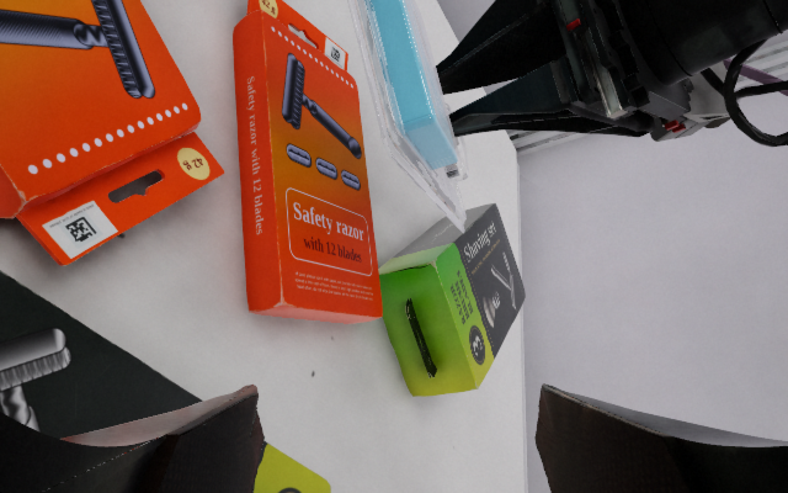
[request] How far is the orange shaving razor box @ (294, 274) beyond where the jaws currently end, along the gripper axis?
[reply] Roughly 15.6cm
[request] How far must the arm move sideways so the gripper is aligned with the orange shaving razor box @ (294, 274)?
[reply] 5.6cm to the left
[request] Question for the scene: gripper goes 46cm ahead in its facing direction — is pixel (239, 170) still beyond it?
[reply] No
[request] What's the lateral misalignment of pixel (293, 67) relative to the jaws?
[reply] 6.4cm to the left
